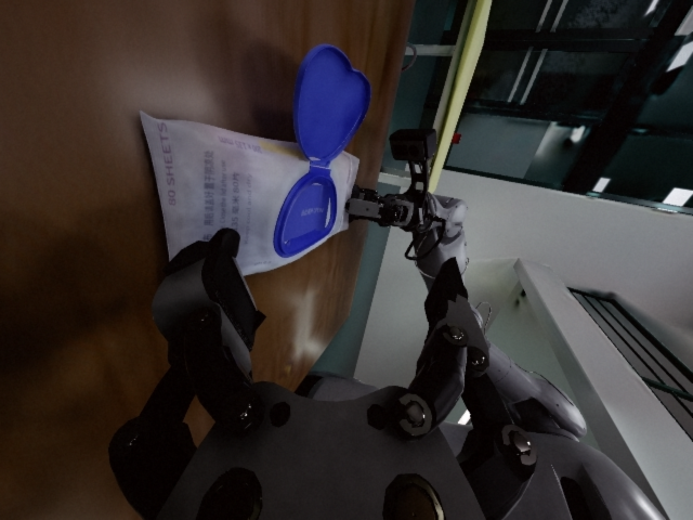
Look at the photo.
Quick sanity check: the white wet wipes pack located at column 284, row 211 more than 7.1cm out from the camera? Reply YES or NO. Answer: YES.
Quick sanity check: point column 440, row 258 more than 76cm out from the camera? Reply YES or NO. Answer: NO.
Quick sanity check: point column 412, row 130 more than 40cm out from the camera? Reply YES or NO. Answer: NO.
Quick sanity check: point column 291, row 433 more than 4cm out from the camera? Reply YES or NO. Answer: YES.
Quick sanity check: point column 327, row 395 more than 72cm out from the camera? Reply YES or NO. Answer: NO.
